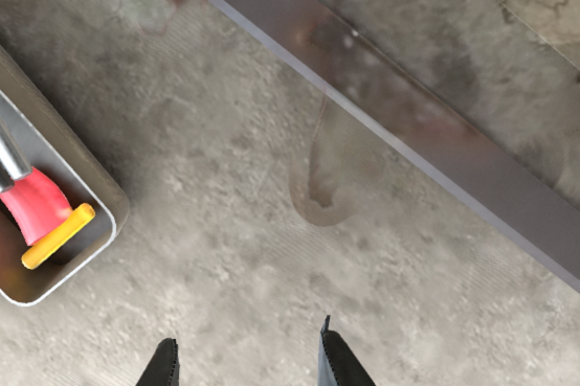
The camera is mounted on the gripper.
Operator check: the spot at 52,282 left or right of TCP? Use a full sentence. Relative to my fingers, the spot at 52,282 is on my left.
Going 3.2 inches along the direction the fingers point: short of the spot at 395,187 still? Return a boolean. True
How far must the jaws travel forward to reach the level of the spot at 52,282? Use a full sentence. Along the tool axis, the spot at 52,282 sits beyond the tool tip by 9.7 centimetres.
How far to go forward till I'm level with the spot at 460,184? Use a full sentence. Along the tool axis, the spot at 460,184 sits beyond the tool tip by 14.5 centimetres.
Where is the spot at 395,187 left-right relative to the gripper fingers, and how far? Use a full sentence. To be in line with the spot at 395,187, the fingertips should slide 9.6 centimetres to the right.
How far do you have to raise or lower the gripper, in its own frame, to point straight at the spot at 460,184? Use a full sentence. The up/down move of the end effector in its own frame that lines it up with the spot at 460,184 is 4.4 centimetres down.
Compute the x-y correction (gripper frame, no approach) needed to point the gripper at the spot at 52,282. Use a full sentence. To center the spot at 52,282 on the tool axis, the gripper moves 10.5 centimetres to the left and 7.6 centimetres down.
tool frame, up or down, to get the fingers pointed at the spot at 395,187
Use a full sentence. To aim directly at the spot at 395,187, the end effector must shift, in its own frame, down.
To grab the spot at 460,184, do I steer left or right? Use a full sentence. Relative to the gripper, the spot at 460,184 is on the right.
